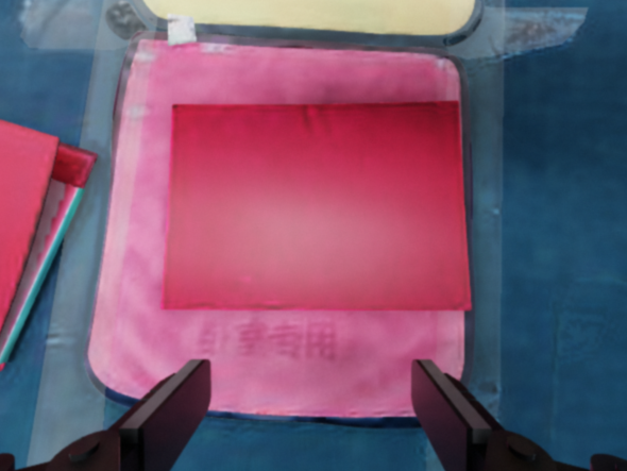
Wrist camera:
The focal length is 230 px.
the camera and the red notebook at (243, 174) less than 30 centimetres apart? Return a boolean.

true

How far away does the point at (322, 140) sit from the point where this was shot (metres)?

0.179 metres from the camera.

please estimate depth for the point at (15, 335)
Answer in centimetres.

I'd say 18.1 centimetres.

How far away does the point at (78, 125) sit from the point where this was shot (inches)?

8.0 inches.

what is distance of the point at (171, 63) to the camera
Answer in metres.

The depth is 0.202 metres.

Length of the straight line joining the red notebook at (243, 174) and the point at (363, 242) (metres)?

About 0.103 metres apart.

